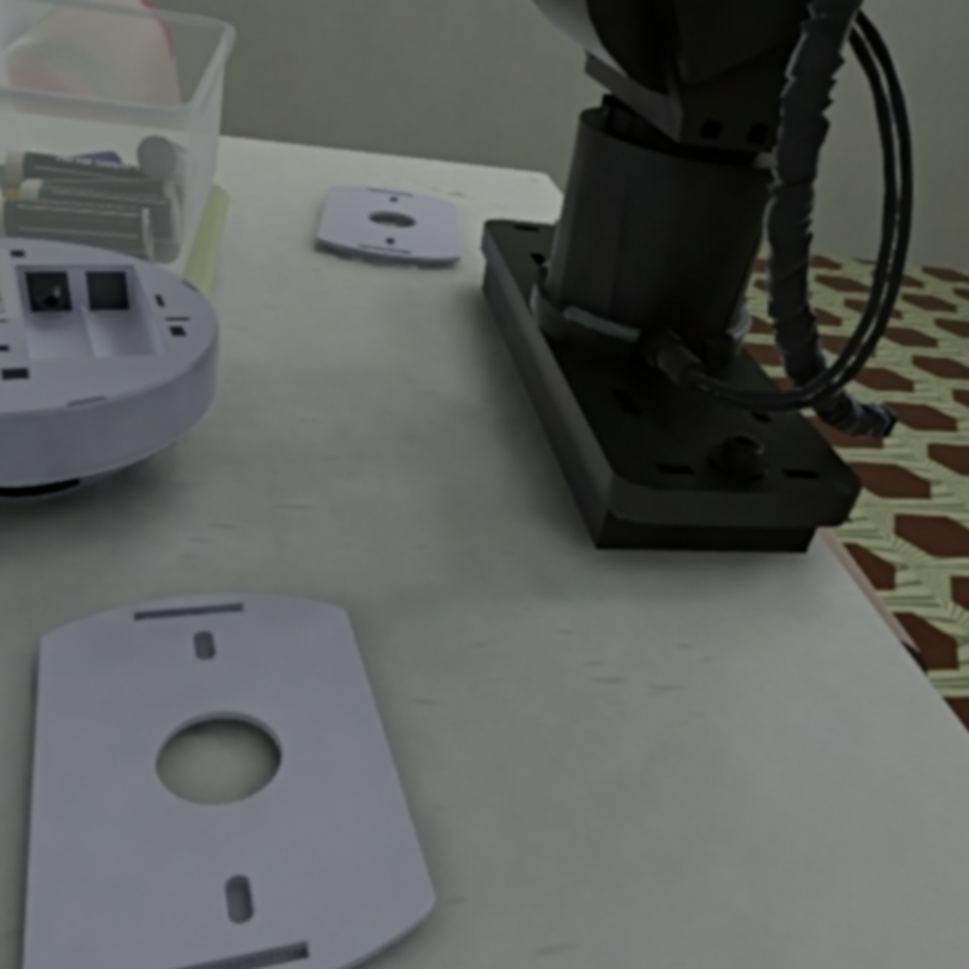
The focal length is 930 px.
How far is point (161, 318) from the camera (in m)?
0.223
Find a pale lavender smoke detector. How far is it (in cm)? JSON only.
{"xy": [81, 368], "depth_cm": 19.8}
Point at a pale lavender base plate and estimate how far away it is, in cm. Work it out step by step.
Pixel: (97, 787)
Edges: (29, 826), (396, 775)
Span in pixels = √((396 - 29)² + (826 - 775)²) = 371 px
Physical span ≈ 6.1 cm
Distance = focal length × physical span / span in pixels = 930 × 6.1 / 371 = 15.3 cm
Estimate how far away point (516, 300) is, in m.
0.316
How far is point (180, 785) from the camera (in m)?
0.166
